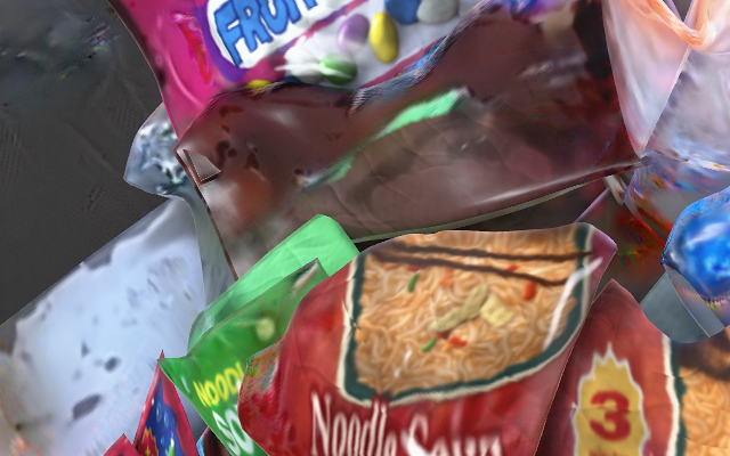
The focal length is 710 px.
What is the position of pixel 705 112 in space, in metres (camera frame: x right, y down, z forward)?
(0.138, -0.047, 0.290)

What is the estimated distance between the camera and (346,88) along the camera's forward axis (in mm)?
406

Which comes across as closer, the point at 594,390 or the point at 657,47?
the point at 594,390

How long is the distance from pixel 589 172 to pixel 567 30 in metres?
0.079

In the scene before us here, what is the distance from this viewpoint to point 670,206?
1.226 feet

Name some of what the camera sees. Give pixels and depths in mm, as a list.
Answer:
- brown bag (448, 143): 375 mm
- red noodle packet (437, 364): 264 mm

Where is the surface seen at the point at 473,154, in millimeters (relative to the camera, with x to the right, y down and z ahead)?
(57, -38, 372)

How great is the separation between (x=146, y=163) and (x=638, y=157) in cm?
31.4

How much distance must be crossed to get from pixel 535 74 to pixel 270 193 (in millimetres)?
163

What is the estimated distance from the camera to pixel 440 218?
14.84 inches

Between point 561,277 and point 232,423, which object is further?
point 232,423

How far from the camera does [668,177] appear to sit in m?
0.349

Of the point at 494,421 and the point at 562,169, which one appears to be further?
the point at 562,169

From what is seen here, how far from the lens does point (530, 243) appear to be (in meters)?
0.285

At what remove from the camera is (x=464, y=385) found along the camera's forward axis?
0.842ft

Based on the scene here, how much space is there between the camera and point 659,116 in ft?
1.031

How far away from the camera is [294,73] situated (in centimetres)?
40.8
